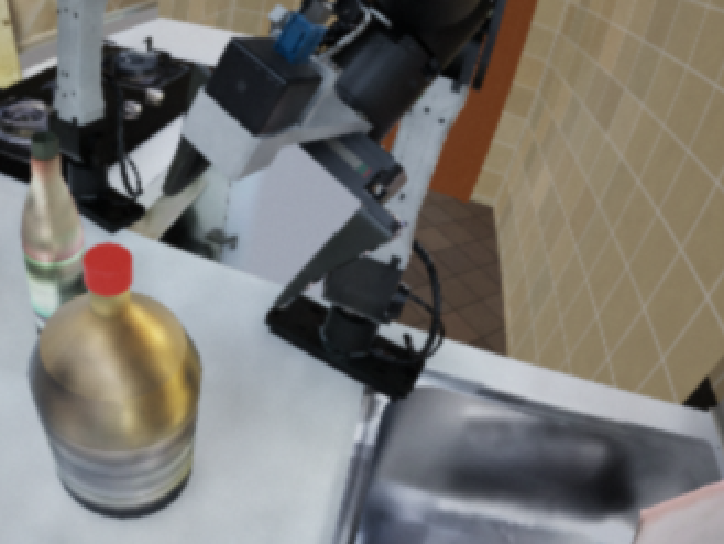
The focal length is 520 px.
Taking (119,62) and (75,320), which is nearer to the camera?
(75,320)

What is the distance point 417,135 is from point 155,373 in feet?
1.077

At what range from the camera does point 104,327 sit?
0.306 meters

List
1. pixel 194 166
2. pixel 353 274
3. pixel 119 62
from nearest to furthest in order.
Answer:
pixel 194 166 < pixel 353 274 < pixel 119 62

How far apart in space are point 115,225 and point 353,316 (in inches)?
14.55

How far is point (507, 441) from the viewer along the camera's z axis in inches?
26.19

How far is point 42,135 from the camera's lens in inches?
15.34

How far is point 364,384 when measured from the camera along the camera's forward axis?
613mm

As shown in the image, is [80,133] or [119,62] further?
[119,62]

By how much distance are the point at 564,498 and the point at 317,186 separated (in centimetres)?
107.1

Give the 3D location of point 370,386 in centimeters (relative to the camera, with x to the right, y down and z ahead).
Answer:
(1.3, 13.6, 61.0)

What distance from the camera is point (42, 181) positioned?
39.5cm

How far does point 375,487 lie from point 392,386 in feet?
0.707

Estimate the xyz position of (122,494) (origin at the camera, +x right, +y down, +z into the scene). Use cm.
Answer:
(-18.4, 18.7, 36.4)

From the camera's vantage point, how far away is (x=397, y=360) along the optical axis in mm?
607

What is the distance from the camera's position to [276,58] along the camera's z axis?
16.9cm

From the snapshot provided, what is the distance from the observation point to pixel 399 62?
0.796 feet
